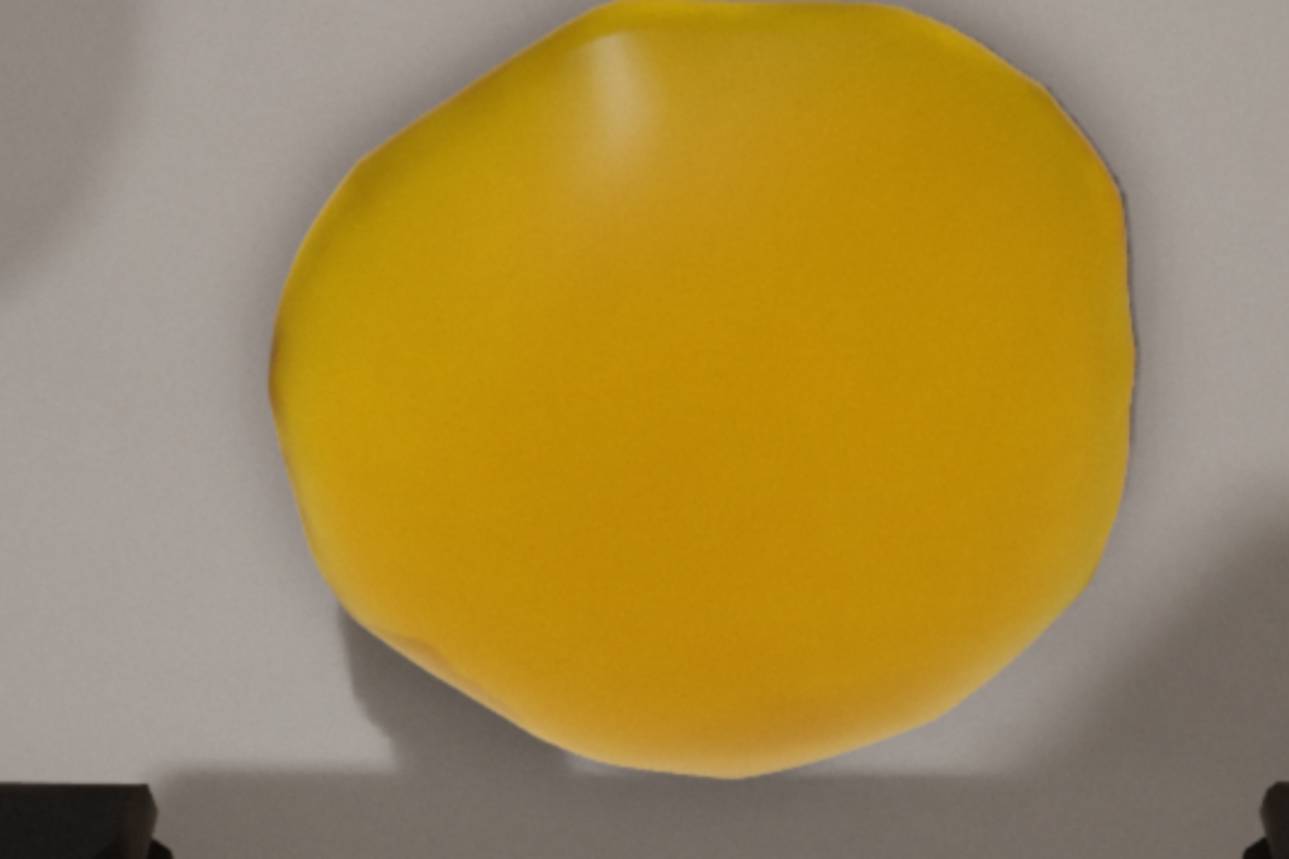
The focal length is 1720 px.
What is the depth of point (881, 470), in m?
0.133
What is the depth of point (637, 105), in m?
0.122
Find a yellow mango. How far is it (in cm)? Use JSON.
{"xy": [680, 313], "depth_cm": 12.6}
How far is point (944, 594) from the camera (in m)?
0.142
